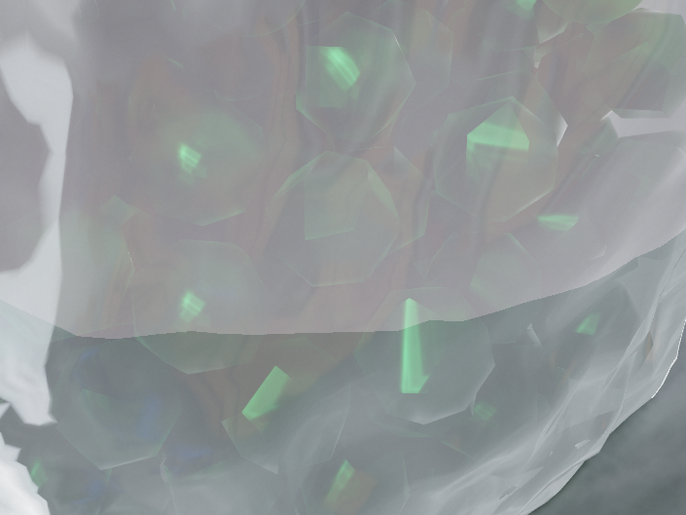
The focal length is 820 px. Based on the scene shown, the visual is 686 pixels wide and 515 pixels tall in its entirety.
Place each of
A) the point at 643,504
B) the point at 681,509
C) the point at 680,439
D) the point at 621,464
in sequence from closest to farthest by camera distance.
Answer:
the point at 681,509 → the point at 643,504 → the point at 680,439 → the point at 621,464

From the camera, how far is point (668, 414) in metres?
0.291

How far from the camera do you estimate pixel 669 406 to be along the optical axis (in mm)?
298

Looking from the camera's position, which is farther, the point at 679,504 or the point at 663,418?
the point at 663,418

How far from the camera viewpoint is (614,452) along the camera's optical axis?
0.994 ft

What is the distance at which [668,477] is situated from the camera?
23.9 cm

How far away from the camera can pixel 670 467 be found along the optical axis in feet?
0.803

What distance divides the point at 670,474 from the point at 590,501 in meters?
0.042

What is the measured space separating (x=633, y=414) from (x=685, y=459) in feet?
0.285

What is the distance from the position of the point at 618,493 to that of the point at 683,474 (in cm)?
3.3

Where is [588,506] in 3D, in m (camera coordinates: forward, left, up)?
(0.273, -0.081, -0.083)

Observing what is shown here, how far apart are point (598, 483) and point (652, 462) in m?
0.029

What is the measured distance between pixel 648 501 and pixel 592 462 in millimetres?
79

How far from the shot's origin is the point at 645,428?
29.8cm

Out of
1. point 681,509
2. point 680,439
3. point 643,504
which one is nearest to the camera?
point 681,509

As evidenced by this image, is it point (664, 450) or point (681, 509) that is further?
point (664, 450)

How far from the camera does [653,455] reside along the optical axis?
0.267 metres

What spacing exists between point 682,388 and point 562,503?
6.2 centimetres

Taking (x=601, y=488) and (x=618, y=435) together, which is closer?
(x=601, y=488)

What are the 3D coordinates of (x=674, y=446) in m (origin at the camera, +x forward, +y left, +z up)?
(0.258, -0.104, -0.059)

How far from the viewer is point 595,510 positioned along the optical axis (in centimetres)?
26.4

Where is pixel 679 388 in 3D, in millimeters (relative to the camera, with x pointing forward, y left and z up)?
(308, -126, -49)

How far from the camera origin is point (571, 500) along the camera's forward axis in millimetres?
293
